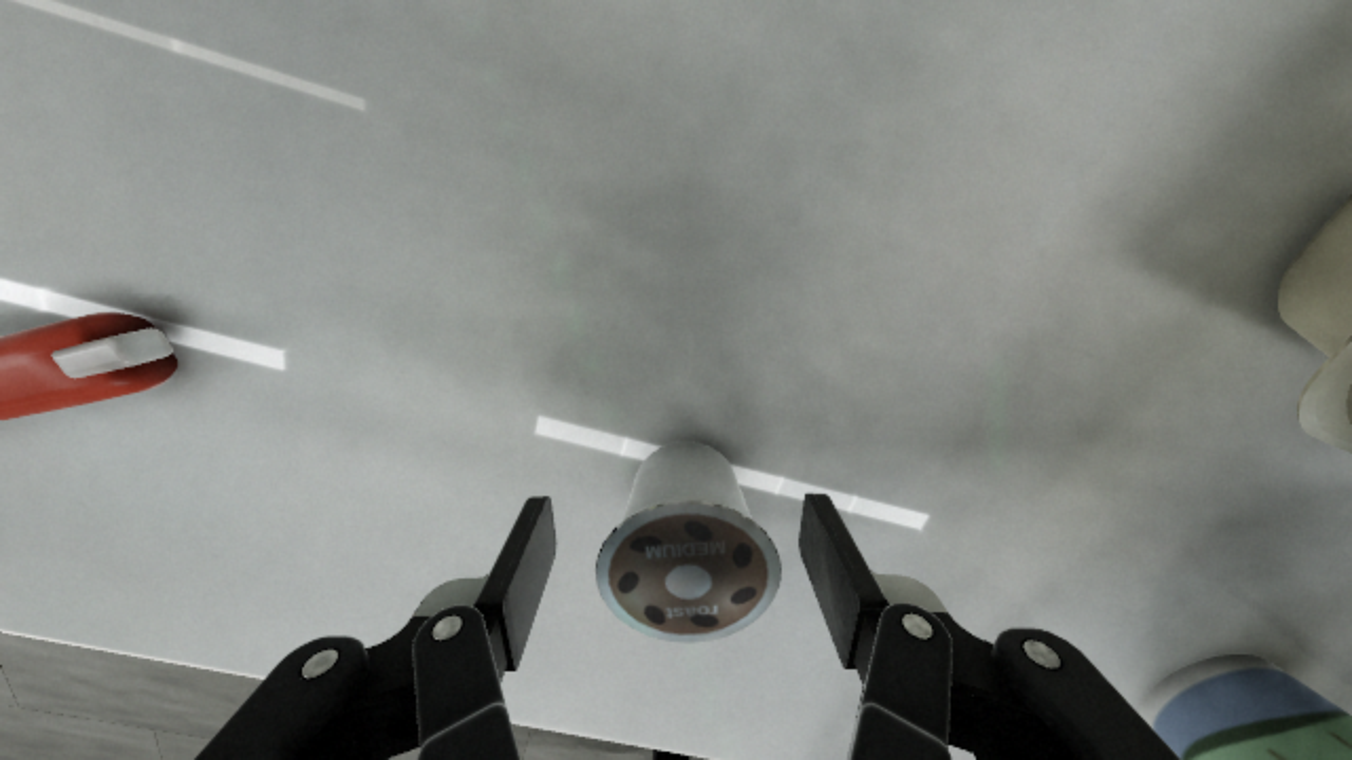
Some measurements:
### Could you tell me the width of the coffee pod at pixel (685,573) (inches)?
About 1.9 inches.

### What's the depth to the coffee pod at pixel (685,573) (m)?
0.116 metres, roughly.

